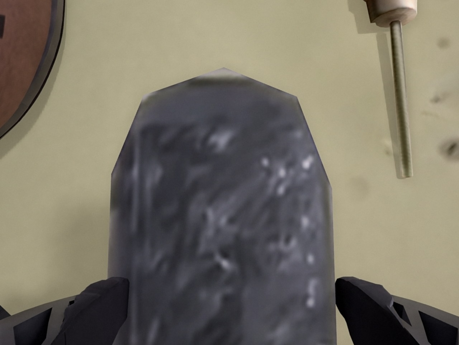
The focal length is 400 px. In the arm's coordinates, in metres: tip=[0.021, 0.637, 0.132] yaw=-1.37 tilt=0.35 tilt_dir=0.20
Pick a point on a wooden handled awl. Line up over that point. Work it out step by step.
Wooden handled awl: at (380, 14)
Where the gripper would land: (225, 284)
Error right in the picture ≈ 0.060 m
Error up in the picture ≈ 0.102 m
Picture right, in the arm's axes = (cos(yaw), sin(yaw)) = (cos(-1.37), sin(-1.37)) = (0.199, -0.980)
Picture up, in the arm's axes = (-sin(yaw), cos(yaw)) = (0.980, 0.199)
Move = error right × picture right + error up × picture up = 0.060 × (0.199, -0.980) + 0.102 × (0.980, 0.199) = (0.112, -0.039) m
New position = tip + move = (0.021, 0.637) + (0.112, -0.039) = (0.133, 0.598) m
Distance to move = √(0.112² + (-0.039)²) = 0.119 m
Lined up to begin with (within 0.02 m)? 0.119 ≥ 0.02, so no
